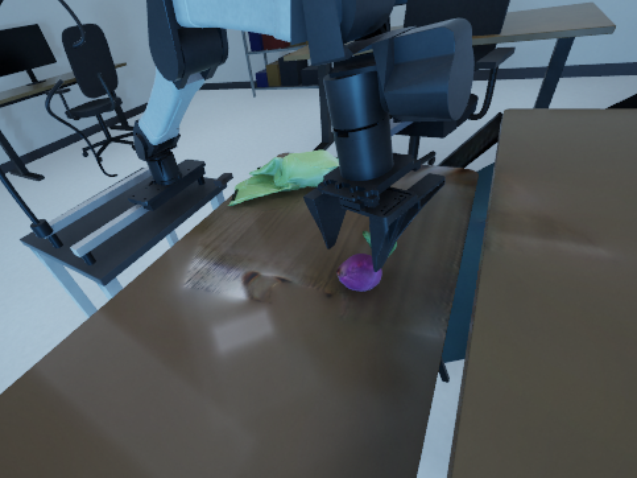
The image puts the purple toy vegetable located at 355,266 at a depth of 39.1 cm.
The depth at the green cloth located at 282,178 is 62.9 cm.
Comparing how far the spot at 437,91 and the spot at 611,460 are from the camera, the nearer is the spot at 611,460.
